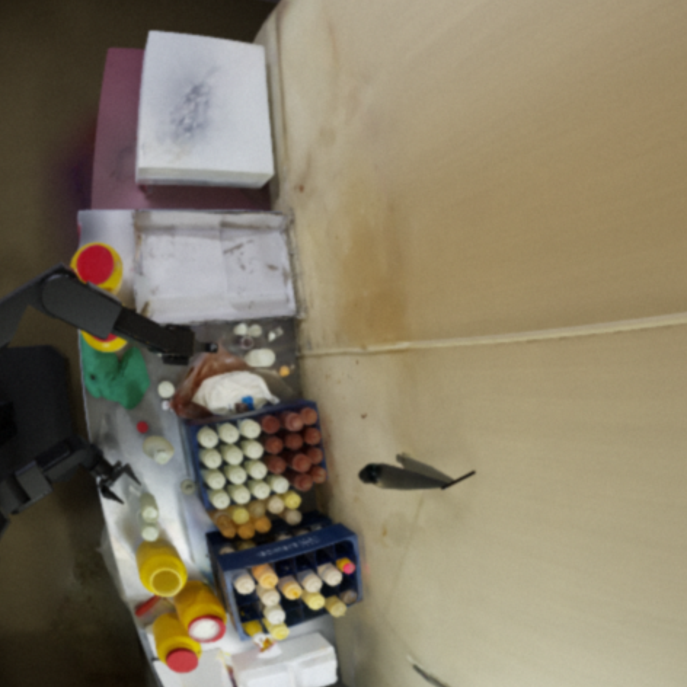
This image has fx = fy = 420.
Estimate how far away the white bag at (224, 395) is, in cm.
141.0
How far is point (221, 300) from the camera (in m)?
1.397
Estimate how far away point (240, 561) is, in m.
1.064
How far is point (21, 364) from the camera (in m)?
1.438
